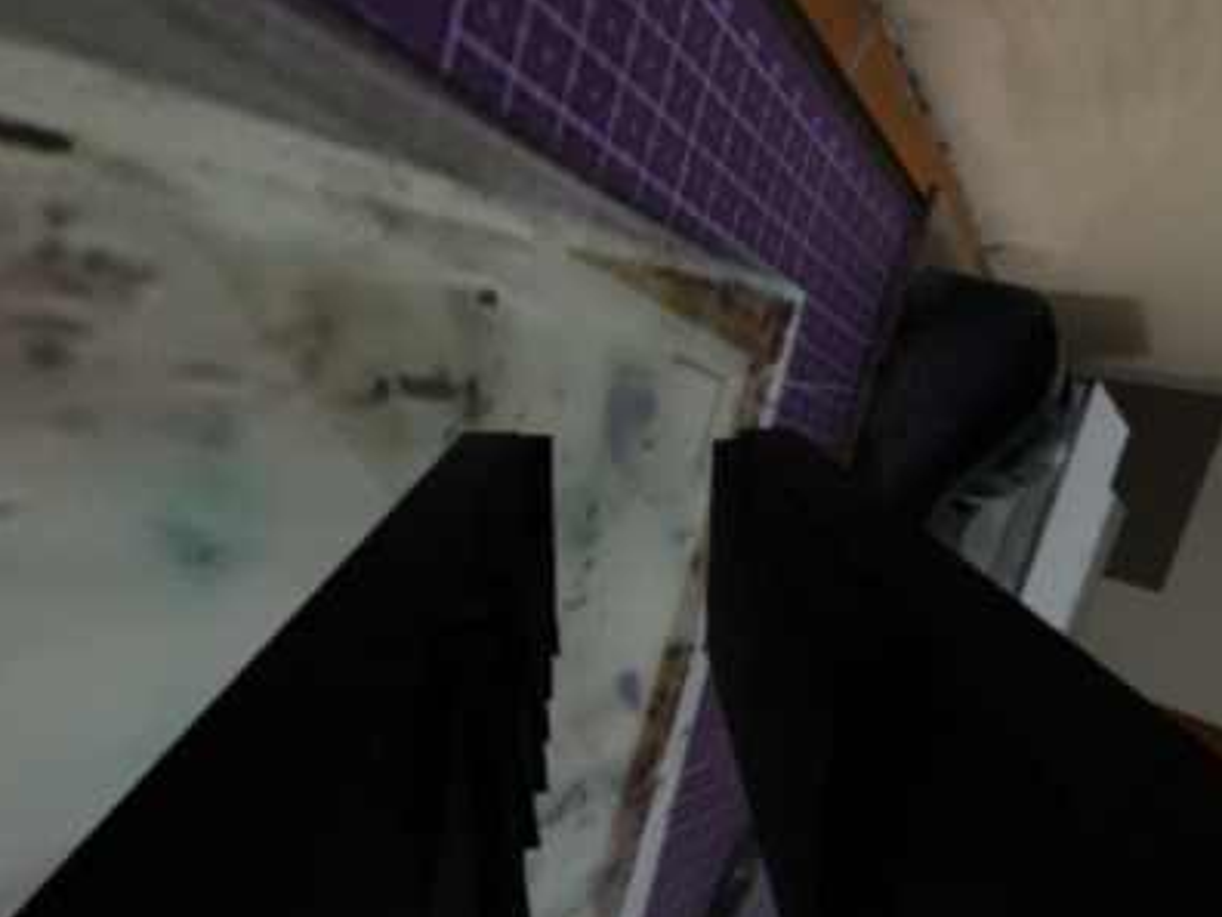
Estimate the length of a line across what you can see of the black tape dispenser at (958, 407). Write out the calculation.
Actual span ~ 5.5 cm
Edges: (877, 381), (1067, 444)
Apparent span = sqrt((1067 - 877)**2 + (444 - 381)**2) = 200 px
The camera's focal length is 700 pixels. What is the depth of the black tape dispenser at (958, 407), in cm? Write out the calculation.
Depth = focal length * actual span / apparent span = 700 * 5.5 / 200 = 19.2 cm
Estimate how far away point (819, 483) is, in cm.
5.9
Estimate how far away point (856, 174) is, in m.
0.172
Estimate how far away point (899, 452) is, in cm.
20.3
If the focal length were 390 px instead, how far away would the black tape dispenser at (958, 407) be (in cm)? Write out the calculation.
Depth = focal length * actual span / apparent span = 390 * 5.5 / 200 = 10.7 cm
